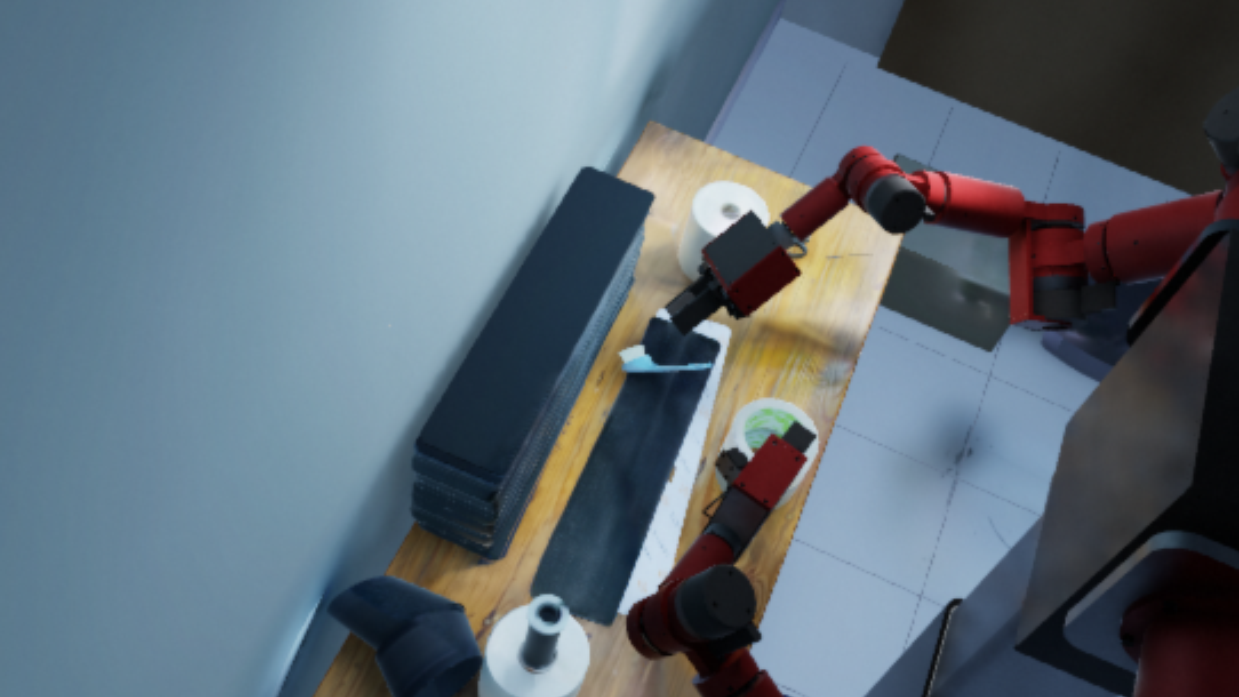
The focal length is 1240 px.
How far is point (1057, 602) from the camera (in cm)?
109.2
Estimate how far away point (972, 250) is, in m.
2.702
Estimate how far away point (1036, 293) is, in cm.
151.4
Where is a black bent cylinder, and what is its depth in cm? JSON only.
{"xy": [421, 647], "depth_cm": 124.5}
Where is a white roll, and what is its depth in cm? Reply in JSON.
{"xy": [501, 689], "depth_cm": 123.5}
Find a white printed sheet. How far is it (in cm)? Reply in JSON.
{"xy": [659, 547], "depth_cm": 146.5}
